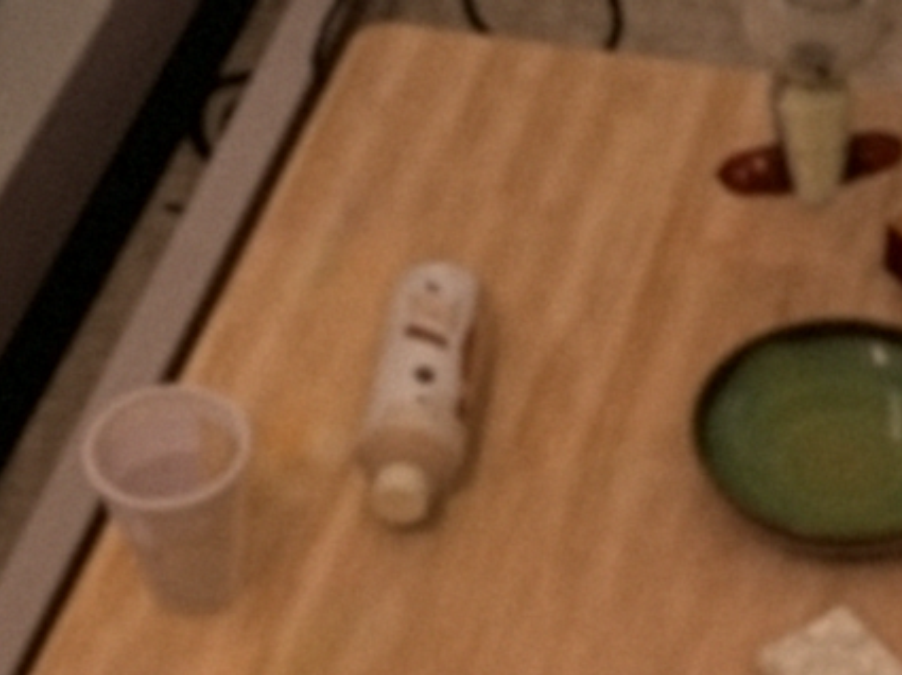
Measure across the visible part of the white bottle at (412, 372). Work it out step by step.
Physical span ≈ 6.7 cm
Endpoints: (377, 366), (475, 385)
Apparent span = √((475 - 377)² + (385 - 366)²) = 100 px
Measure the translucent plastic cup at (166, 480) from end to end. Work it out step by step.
Physical span ≈ 14.6 cm
Endpoints: (166, 386), (166, 609)
Apparent span = 609 - 386 = 223 px
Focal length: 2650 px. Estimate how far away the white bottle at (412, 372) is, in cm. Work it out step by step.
Distance = focal length · physical span / apparent span = 2650 · 6.7 / 100 = 177.6 cm
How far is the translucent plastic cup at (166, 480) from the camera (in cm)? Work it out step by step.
Distance = focal length · physical span / apparent span = 2650 · 14.6 / 223 = 173.5 cm
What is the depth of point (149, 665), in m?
1.70
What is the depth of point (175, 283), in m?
2.41
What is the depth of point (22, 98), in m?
2.44
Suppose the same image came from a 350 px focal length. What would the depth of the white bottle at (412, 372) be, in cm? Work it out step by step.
Distance = focal length · physical span / apparent span = 350 · 6.7 / 100 = 23.4 cm
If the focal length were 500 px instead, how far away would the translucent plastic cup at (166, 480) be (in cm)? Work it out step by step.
Distance = focal length · physical span / apparent span = 500 · 14.6 / 223 = 32.7 cm
